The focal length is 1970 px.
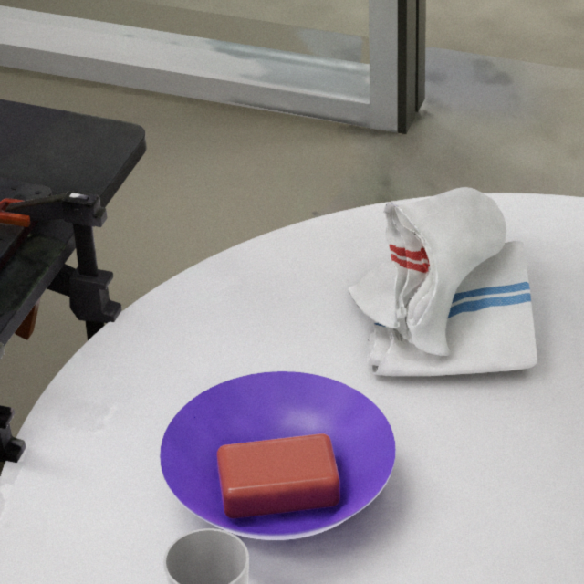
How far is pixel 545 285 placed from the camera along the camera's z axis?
1.919 meters

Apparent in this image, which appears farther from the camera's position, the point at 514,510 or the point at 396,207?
the point at 396,207

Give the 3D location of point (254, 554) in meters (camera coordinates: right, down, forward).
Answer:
(-0.032, 0.220, 1.652)

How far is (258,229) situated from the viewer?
3.225 m

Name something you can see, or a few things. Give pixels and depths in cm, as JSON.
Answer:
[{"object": "red rectangular block", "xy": [253, 475], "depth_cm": 167.0}, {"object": "white towel", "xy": [440, 255], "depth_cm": 177.9}]

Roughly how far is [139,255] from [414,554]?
1.598 meters

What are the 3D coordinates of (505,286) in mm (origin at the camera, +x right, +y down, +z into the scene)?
(200, -5, 1853)

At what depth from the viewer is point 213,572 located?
1561 millimetres

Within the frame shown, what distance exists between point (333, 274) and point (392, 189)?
1.370 metres

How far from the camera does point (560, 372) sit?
5.965 ft

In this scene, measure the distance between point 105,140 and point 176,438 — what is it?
40.7 centimetres

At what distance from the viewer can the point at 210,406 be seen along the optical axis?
1734 millimetres

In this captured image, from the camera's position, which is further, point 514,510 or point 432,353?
point 432,353

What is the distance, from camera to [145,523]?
168.5cm

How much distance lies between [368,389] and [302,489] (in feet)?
0.578

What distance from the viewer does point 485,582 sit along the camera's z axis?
161.9 centimetres

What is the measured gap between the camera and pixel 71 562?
5.419 ft

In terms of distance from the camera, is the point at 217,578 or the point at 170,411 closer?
the point at 217,578
